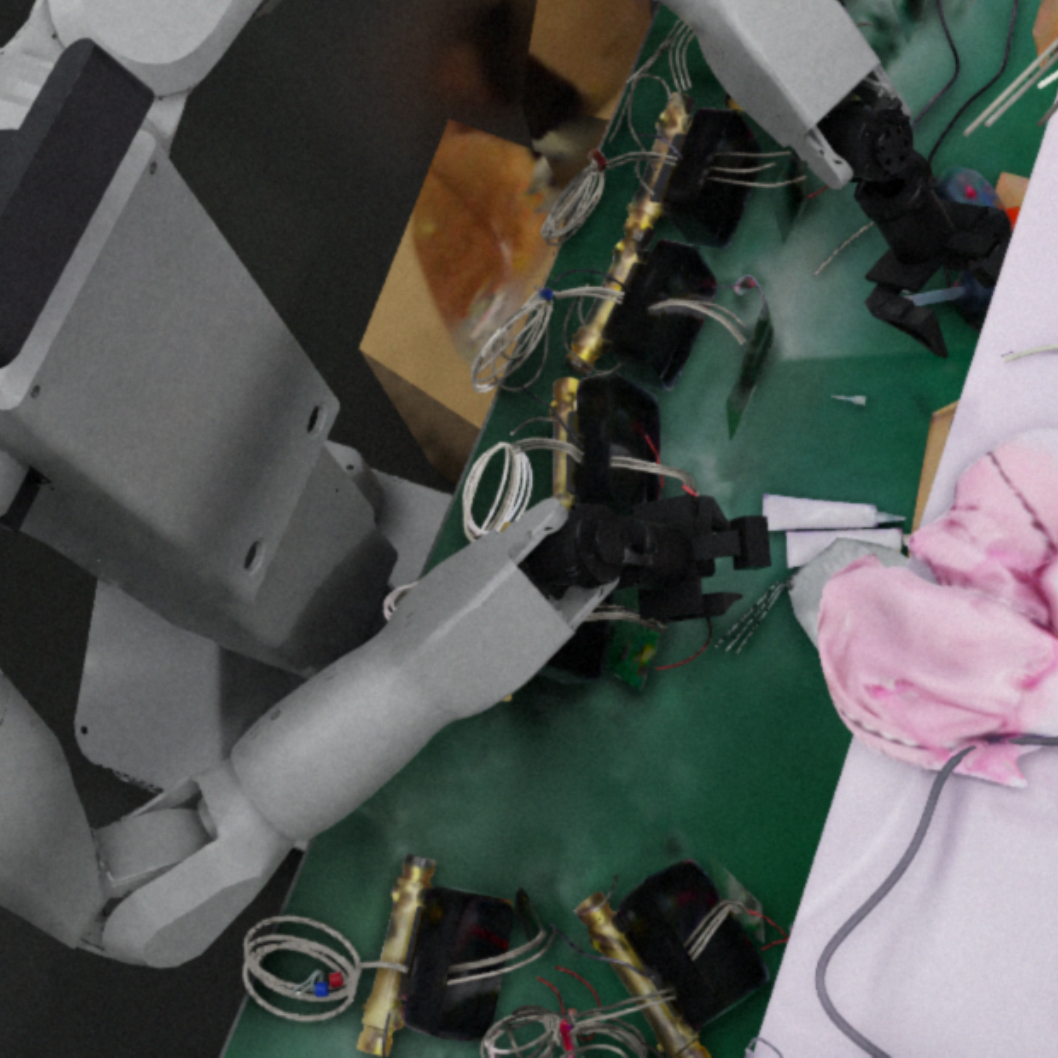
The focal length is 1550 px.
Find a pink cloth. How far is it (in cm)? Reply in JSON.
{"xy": [1011, 604], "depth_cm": 97.7}
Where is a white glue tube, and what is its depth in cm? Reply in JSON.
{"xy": [780, 507], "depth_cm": 153.6}
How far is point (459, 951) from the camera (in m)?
1.379
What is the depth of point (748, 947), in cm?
138.3
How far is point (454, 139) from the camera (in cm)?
208.0
